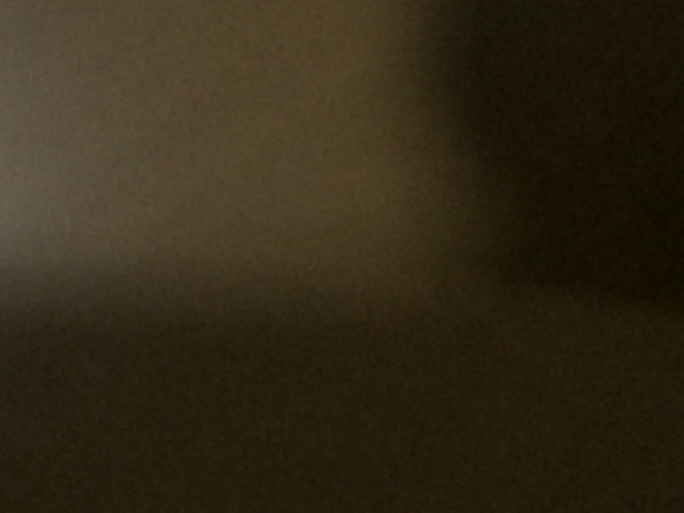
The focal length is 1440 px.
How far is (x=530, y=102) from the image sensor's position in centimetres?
8.3

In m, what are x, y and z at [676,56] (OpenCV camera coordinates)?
(0.019, -0.011, 0.084)

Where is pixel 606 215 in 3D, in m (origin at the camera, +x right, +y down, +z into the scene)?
(0.015, -0.002, 0.084)

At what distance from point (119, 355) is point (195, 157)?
12 millimetres

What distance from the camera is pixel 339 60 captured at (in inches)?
3.18

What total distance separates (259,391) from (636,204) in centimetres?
2.4

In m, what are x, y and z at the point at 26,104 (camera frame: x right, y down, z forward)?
(-0.018, -0.008, 0.078)

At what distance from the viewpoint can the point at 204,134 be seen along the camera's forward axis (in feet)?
0.263

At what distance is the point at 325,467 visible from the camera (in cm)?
8.3

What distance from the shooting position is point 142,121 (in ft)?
0.261

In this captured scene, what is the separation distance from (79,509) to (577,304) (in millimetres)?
31

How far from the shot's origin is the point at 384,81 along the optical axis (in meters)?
0.081

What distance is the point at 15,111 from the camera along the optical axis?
78 mm

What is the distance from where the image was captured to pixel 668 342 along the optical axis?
0.085 meters

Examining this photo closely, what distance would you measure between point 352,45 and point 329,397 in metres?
0.020

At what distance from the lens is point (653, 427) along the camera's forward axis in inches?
3.37
